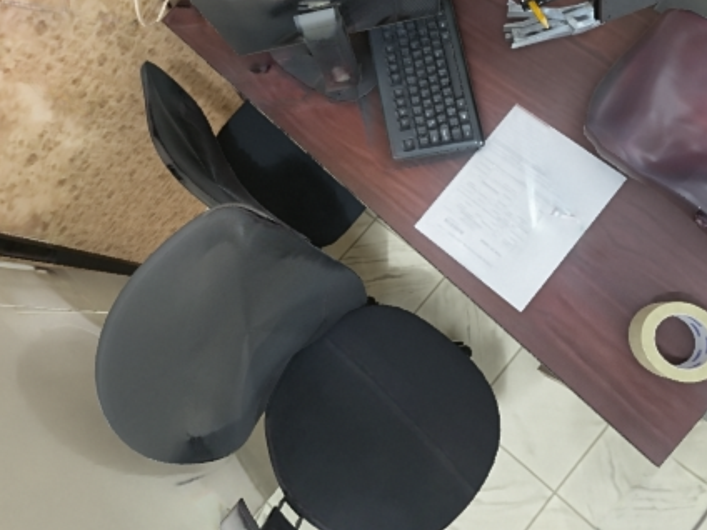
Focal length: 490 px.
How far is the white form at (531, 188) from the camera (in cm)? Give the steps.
True span ≈ 28.3 cm
Opposite edges: (467, 269), (570, 140)
Span in pixels = √((570 − 467)² + (269 − 140)²) = 165 px
Depth = focal length × true span ÷ span in pixels = 490 × 28.3 ÷ 165 = 84.0 cm
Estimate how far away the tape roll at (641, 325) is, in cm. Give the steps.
True span ≈ 10.9 cm
Opposite edges: (677, 301), (677, 380)
Span in pixels = 380 − 301 = 79 px
Depth = focal length × true span ÷ span in pixels = 490 × 10.9 ÷ 79 = 67.6 cm
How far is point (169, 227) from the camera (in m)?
1.606
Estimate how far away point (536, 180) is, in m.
0.823
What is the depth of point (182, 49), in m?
1.139
